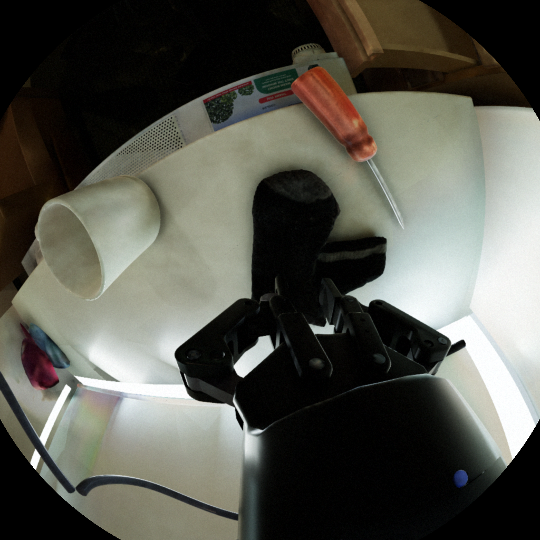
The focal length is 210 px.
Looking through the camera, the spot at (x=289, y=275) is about 20.6 centimeters away.
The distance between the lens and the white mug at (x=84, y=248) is 16.4 centimeters.
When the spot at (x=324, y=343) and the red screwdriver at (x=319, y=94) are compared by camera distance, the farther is the red screwdriver at (x=319, y=94).
